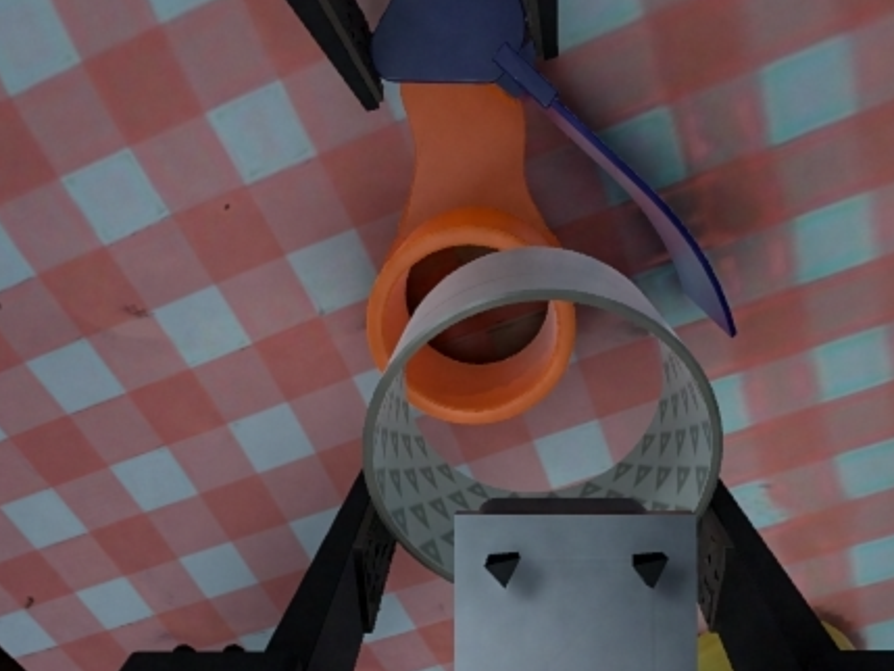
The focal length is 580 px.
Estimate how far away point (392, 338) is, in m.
0.21
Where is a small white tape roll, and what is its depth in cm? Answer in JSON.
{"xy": [390, 469], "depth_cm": 14.5}
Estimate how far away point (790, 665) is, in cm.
10.0
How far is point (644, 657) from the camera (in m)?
0.07
